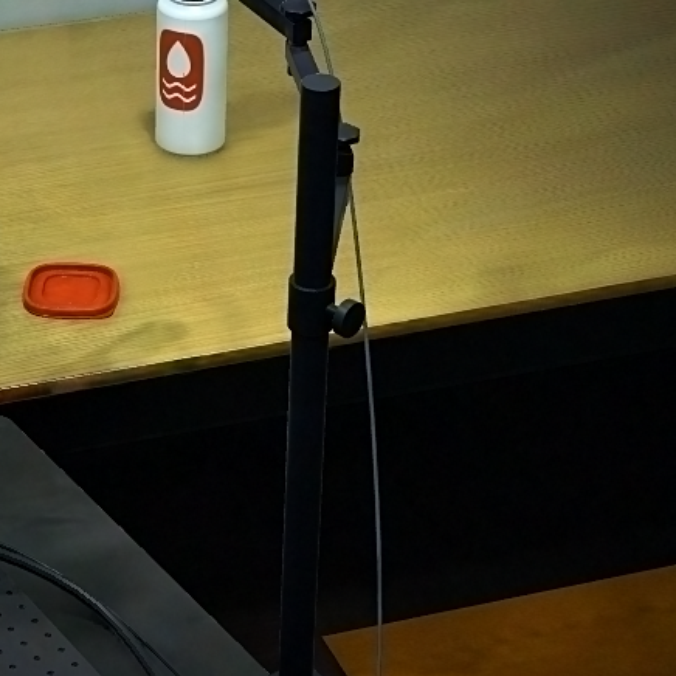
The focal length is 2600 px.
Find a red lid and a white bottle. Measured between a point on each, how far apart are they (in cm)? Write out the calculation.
Red lid: at (67, 300), depth ≈ 306.0 cm
White bottle: at (186, 117), depth ≈ 334.6 cm
Offset across the image ≈ 28.2 cm
Depth offset = 334.6 - 306.0 = 28.6 cm
Total distance = √(offset across the image² + depth offset²) = √(28.2² + 28.6²) = 40.2 cm
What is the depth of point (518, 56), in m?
3.641
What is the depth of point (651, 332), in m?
4.365
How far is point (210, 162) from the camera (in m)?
3.368
